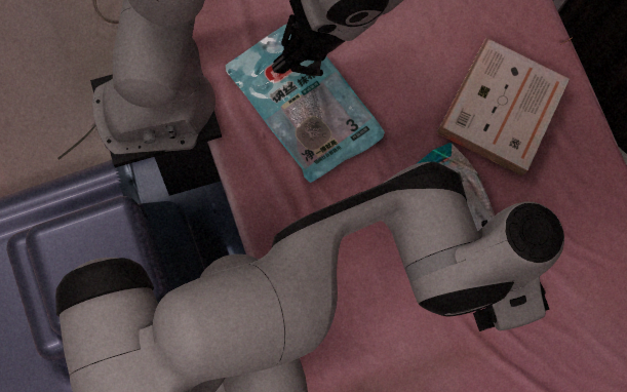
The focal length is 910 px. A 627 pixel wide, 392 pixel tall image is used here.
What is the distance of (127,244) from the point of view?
62.72 inches

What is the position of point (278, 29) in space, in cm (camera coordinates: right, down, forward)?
(-6.6, -31.6, 173.6)

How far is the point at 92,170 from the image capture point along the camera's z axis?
2.009 m

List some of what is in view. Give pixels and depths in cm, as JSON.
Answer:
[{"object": "light blue packet", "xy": [330, 125], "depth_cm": 169.1}]

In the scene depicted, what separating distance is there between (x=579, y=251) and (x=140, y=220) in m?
0.792

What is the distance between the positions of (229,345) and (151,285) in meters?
0.132

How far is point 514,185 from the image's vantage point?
1.692 metres

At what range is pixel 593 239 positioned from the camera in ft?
5.492

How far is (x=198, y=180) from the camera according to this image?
6.405 ft

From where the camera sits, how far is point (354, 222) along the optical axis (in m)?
1.012

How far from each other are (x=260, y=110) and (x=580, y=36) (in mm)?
914

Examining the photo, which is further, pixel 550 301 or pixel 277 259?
pixel 550 301

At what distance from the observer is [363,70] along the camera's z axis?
5.688 ft

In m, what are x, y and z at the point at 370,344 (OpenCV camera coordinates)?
(0.101, 0.260, 1.603)

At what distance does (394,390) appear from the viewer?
1585 mm

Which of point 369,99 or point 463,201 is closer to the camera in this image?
point 463,201

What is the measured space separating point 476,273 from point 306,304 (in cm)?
22.2

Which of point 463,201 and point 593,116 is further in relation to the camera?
point 593,116
